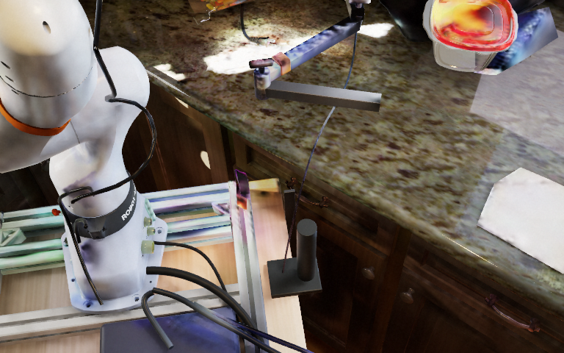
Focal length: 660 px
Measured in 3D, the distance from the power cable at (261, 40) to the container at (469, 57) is 41.0 cm.
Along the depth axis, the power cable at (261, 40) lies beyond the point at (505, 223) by 24.5 cm.
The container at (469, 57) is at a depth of 125.5 cm.
